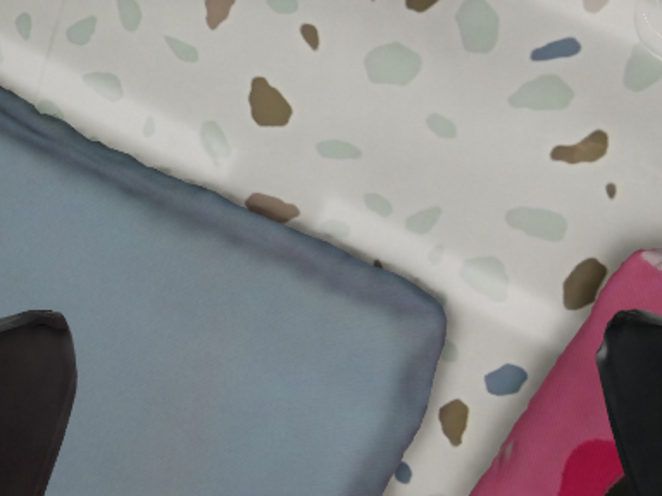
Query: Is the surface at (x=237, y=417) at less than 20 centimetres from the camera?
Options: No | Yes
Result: No
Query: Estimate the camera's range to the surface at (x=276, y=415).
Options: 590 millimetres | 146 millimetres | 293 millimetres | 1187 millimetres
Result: 293 millimetres
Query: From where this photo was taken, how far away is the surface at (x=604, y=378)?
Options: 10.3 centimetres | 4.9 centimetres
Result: 10.3 centimetres
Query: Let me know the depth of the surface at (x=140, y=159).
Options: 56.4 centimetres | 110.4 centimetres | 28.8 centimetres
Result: 28.8 centimetres
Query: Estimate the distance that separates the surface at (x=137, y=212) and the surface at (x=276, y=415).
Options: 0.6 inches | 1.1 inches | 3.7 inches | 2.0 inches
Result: 3.7 inches
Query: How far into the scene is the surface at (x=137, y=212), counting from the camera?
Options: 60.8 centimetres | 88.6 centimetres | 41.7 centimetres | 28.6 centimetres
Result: 28.6 centimetres
